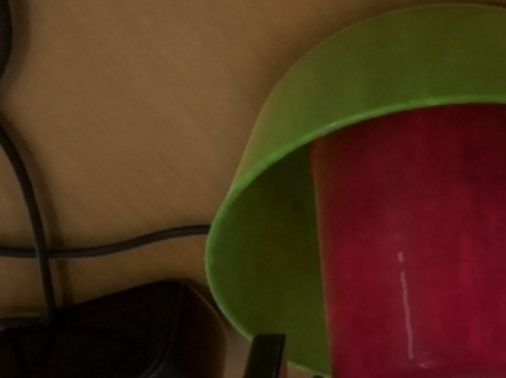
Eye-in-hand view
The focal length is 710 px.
What translation of the gripper, in its own frame, lands the fingertips on the surface at (187, 363)? 82 millimeters to the left, 36 millimeters down, 61 millimeters forward
How much reach is still needed along the approach axis to get level with the surface at (83, 79)? ~34 millimeters
Looking at the gripper, is the surface at (83, 79) off to its left or its right? Left
